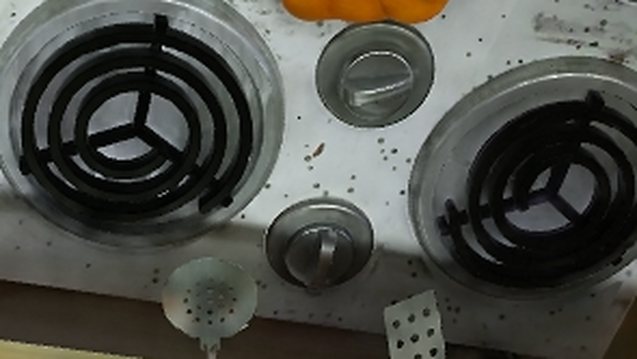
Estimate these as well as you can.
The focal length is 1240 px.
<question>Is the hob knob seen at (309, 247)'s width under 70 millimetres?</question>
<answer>yep</answer>
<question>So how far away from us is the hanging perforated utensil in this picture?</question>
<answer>564 millimetres</answer>
